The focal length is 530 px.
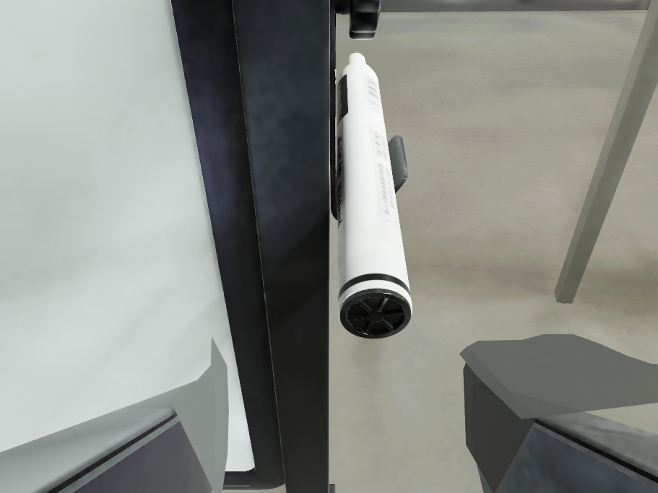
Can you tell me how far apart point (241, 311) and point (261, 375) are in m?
0.037

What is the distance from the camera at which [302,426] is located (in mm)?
206

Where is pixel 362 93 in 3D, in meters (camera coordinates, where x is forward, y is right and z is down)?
(0.171, 0.011, -0.049)

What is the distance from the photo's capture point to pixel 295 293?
0.159 m

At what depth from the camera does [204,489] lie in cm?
7.0

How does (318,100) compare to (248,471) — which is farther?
(248,471)

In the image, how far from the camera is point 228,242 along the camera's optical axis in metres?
0.164

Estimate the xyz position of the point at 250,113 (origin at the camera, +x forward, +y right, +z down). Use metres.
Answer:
(0.121, -0.018, -0.030)

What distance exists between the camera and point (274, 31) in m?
0.109

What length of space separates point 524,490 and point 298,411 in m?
0.145

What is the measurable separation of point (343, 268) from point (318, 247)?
31mm

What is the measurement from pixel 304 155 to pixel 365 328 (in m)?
0.044

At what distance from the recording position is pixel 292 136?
0.410ft

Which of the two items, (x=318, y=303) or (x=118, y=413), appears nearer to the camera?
(x=118, y=413)

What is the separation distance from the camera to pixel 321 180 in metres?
0.133

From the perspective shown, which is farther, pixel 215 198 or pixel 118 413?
pixel 215 198

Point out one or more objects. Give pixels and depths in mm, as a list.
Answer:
- marker pen [360, 268]: 113 mm

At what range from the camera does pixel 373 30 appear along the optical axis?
0.120 m
